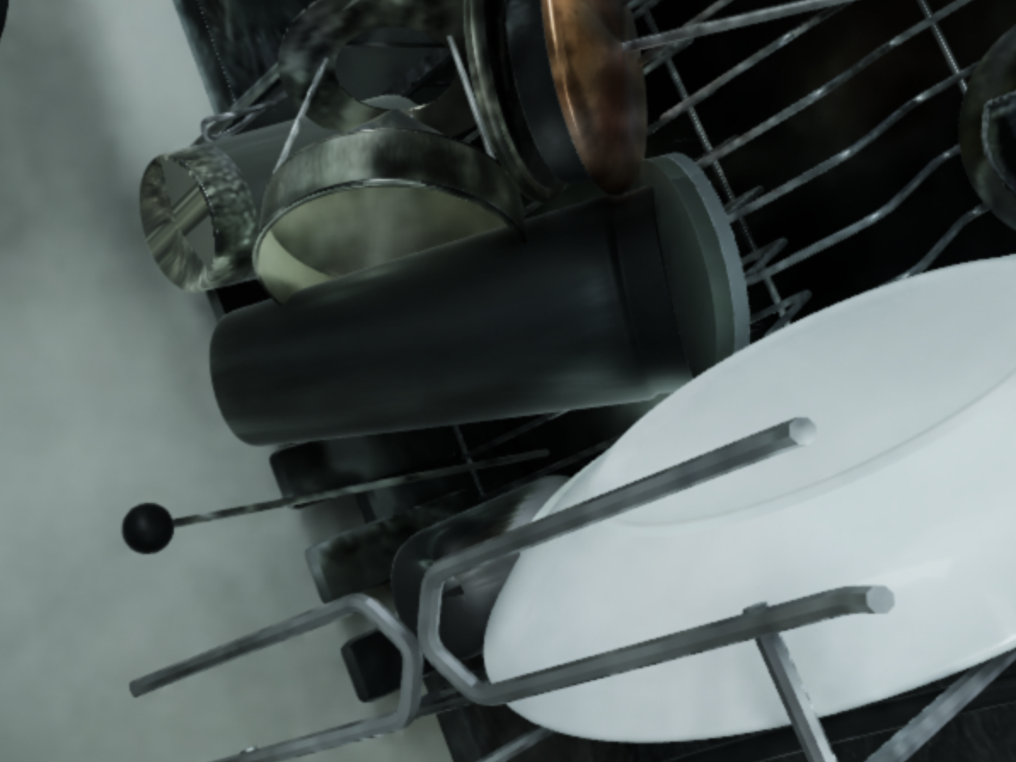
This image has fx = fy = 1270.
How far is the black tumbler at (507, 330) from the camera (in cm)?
49.4
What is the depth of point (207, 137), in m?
0.55
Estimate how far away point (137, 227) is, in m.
0.62
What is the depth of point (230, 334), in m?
0.51
